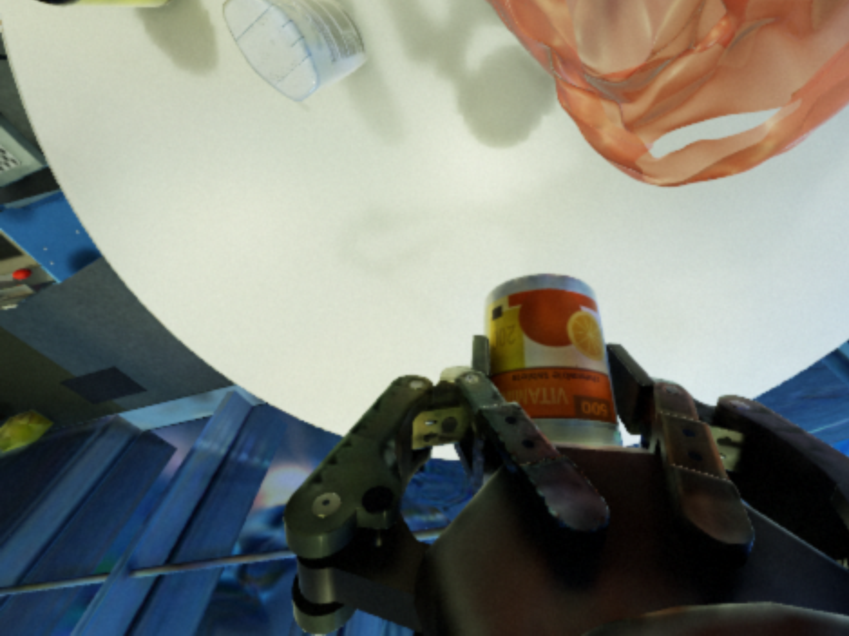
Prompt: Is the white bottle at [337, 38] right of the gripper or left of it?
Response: From what I can see, left.

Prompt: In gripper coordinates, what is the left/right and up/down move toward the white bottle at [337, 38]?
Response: The gripper should go 0.116 meters left and 0.162 meters up.

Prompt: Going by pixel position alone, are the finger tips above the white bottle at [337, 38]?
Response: No.

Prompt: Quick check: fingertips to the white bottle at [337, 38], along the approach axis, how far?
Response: 0.083 meters more.

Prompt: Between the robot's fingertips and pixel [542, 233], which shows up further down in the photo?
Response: In the photo, the robot's fingertips appear further down.

